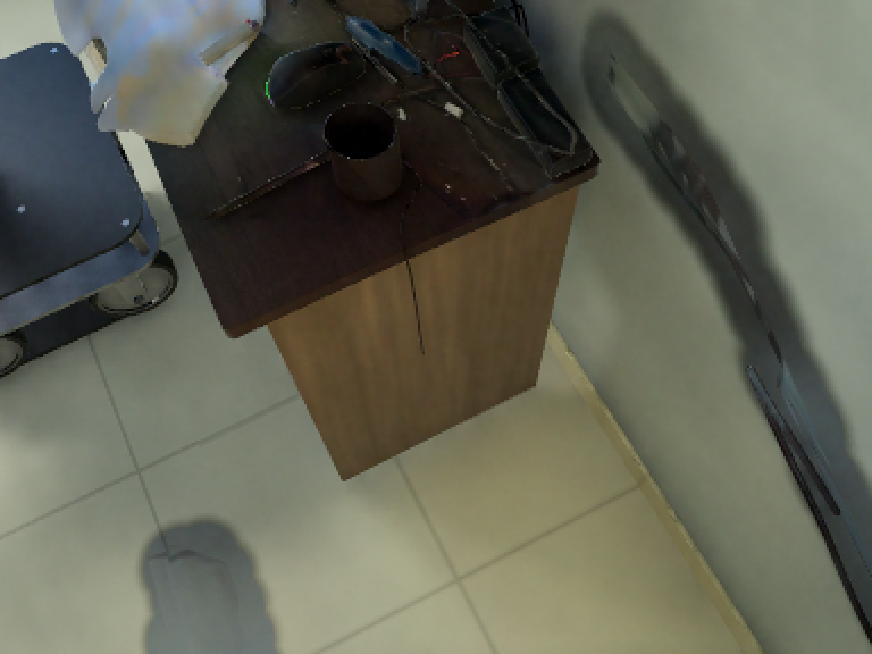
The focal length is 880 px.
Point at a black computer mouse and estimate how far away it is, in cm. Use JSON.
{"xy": [314, 64], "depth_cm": 101.9}
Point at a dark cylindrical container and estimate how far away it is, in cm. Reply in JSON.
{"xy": [371, 132], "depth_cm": 97.4}
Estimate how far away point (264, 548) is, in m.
1.59
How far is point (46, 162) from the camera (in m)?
1.52
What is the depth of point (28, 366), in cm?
178.0
